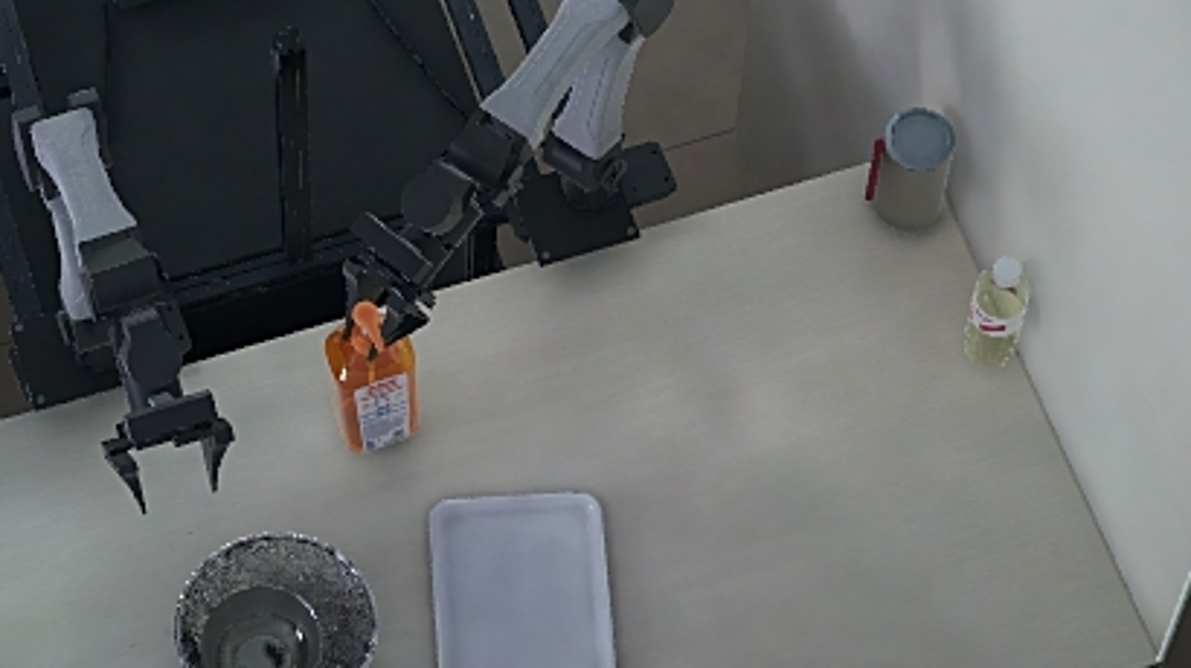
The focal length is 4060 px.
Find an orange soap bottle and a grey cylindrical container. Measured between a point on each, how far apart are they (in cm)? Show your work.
Orange soap bottle: at (384, 416), depth ~ 450.7 cm
Grey cylindrical container: at (913, 152), depth ~ 462.5 cm
Difference in the image plane ~ 66.6 cm
Depth difference = 462.5 - 450.7 = 11.8 cm
Total distance = sqrt(difference in the image plane**2 + depth difference**2) = sqrt(66.6**2 + 11.8**2) = 67.6 cm
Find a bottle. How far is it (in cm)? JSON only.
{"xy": [992, 323], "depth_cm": 455.2}
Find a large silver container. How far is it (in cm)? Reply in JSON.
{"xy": [370, 631], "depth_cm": 440.1}
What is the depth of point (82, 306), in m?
4.456
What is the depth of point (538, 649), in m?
4.461
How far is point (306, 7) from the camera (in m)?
4.871
